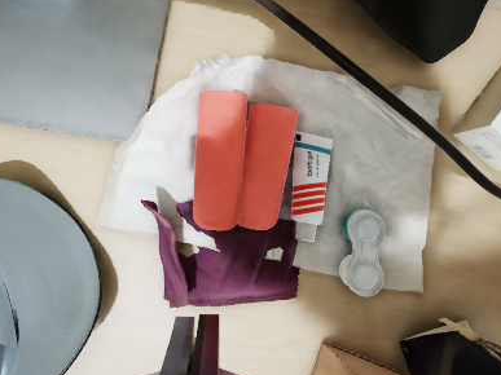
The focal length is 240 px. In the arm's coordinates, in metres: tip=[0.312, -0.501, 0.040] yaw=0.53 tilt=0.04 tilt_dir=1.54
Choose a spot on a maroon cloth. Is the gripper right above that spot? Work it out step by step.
Maroon cloth: pixel (223, 274)
Where the gripper would land: (205, 257)
Gap right in the picture ≈ 0.015 m
Gap up in the picture ≈ -0.012 m
Picture right, in the arm's axes = (cos(yaw), sin(yaw)) = (cos(0.53), sin(0.53)) = (0.863, 0.506)
Picture up, in the arm's axes = (-sin(yaw), cos(yaw)) = (-0.506, 0.863)
Move = gap right × picture right + gap up × picture up = 0.015 × (0.863, 0.506) + (-0.012) × (-0.506, 0.863) = (0.019, -0.003) m
New position = tip + move = (0.312, -0.501) + (0.019, -0.003) = (0.331, -0.504) m
Distance to move = √(0.019² + (-0.003)²) = 0.019 m
Lined up (within 0.02 m)? 0.019 < 0.02, so yes
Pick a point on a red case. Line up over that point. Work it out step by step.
Red case: pixel (224, 153)
Where the gripper would land: (205, 257)
Gap right in the picture ≈ 0.016 m
Gap up in the picture ≈ 0.086 m
Picture right, in the arm's axes = (cos(yaw), sin(yaw)) = (cos(0.53), sin(0.53)) = (0.863, 0.506)
Picture up, in the arm's axes = (-sin(yaw), cos(yaw)) = (-0.506, 0.863)
Move = gap right × picture right + gap up × picture up = 0.016 × (0.863, 0.506) + 0.086 × (-0.506, 0.863) = (-0.030, 0.082) m
New position = tip + move = (0.312, -0.501) + (-0.030, 0.082) = (0.282, -0.419) m
Distance to move = √((-0.030)² + 0.082²) = 0.087 m
Lined up before moving (within 0.02 m)? 0.087 ≥ 0.02, so no
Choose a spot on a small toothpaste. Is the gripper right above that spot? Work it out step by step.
Small toothpaste: pixel (310, 192)
Where the gripper would land: (205, 257)
Gap right in the picture ≈ 0.083 m
Gap up in the picture ≈ 0.055 m
Picture right, in the arm's axes = (cos(yaw), sin(yaw)) = (cos(0.53), sin(0.53)) = (0.863, 0.506)
Picture up, in the arm's axes = (-sin(yaw), cos(yaw)) = (-0.506, 0.863)
Move = gap right × picture right + gap up × picture up = 0.083 × (0.863, 0.506) + 0.055 × (-0.506, 0.863) = (0.044, 0.089) m
New position = tip + move = (0.312, -0.501) + (0.044, 0.089) = (0.356, -0.412) m
Distance to move = √(0.044² + 0.089²) = 0.099 m
Lined up (within 0.02 m)? 0.099 ≥ 0.02, so no
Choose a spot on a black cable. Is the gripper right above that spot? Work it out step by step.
Black cable: pixel (453, 154)
Where the gripper would land: (205, 257)
Gap right in the picture ≈ 0.160 m
Gap up in the picture ≈ 0.079 m
Picture right, in the arm's axes = (cos(yaw), sin(yaw)) = (cos(0.53), sin(0.53)) = (0.863, 0.506)
Picture up, in the arm's axes = (-sin(yaw), cos(yaw)) = (-0.506, 0.863)
Move = gap right × picture right + gap up × picture up = 0.160 × (0.863, 0.506) + 0.079 × (-0.506, 0.863) = (0.098, 0.149) m
New position = tip + move = (0.312, -0.501) + (0.098, 0.149) = (0.410, -0.352) m
Distance to move = √(0.098² + 0.149²) = 0.178 m
Lined up (within 0.02 m)? 0.178 ≥ 0.02, so no
